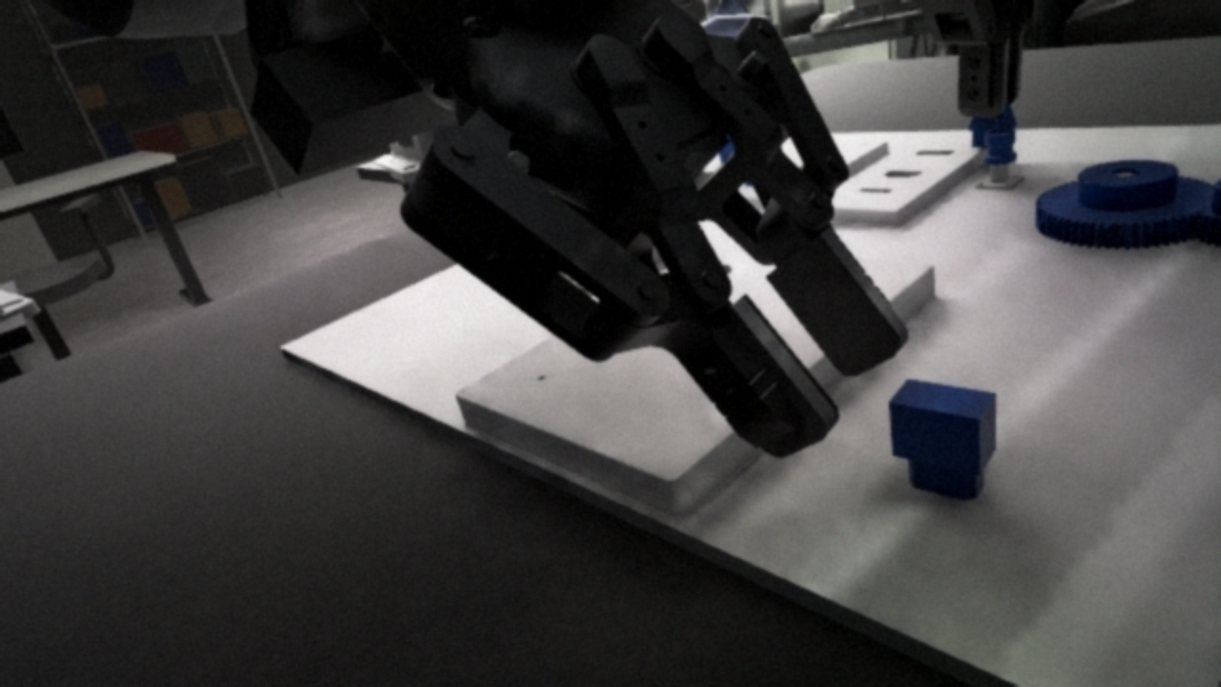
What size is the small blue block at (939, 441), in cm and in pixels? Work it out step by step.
Actual size: about 2.8 cm
Edges: (931, 492), (948, 385)
Apparent size = sqrt((948 - 931)^2 + (492 - 385)^2) = 108 px
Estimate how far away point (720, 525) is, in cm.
20.1
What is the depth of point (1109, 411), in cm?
20.9
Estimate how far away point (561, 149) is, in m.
0.177
